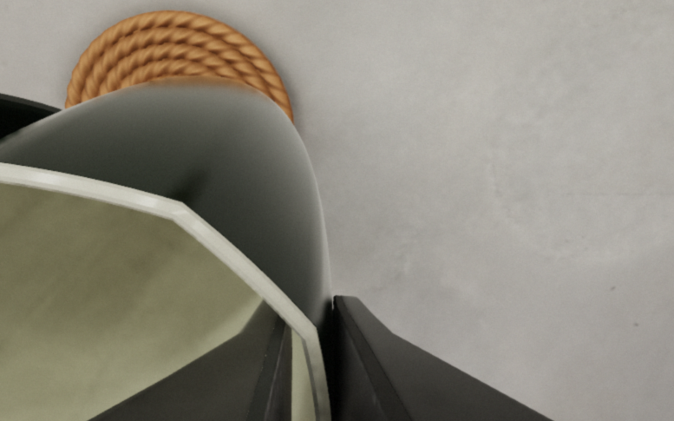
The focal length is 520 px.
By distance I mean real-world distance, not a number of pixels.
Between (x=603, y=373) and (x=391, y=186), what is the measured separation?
0.513 ft

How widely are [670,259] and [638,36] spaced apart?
109 mm

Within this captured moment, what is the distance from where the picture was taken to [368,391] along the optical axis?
0.203 ft

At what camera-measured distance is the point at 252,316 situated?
85mm

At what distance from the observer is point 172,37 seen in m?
0.206

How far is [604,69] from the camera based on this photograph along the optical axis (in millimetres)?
221

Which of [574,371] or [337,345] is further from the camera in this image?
[574,371]

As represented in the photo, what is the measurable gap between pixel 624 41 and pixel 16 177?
0.228 meters

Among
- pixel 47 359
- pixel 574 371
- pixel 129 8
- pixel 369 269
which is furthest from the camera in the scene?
pixel 574 371

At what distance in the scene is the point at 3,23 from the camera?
8.19 inches

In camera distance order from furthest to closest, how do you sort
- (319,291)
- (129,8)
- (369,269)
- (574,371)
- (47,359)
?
(574,371)
(369,269)
(129,8)
(47,359)
(319,291)

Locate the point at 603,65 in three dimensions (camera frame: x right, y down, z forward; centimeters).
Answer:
(10.9, -6.0, 22.1)

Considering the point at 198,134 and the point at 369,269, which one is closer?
the point at 198,134

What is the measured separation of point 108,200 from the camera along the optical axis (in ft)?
0.214

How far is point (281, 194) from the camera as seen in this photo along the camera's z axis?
0.313 feet

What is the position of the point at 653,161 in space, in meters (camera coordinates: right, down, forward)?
(0.138, -0.022, 0.239)

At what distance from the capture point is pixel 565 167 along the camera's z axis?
0.240m

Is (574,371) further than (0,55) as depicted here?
Yes

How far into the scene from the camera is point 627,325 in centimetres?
27.7

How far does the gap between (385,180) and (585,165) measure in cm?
8.8

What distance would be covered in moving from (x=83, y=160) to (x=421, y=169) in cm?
18.5

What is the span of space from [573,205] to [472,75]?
79mm

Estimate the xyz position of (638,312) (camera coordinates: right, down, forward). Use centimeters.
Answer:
(14.8, 5.0, 27.3)
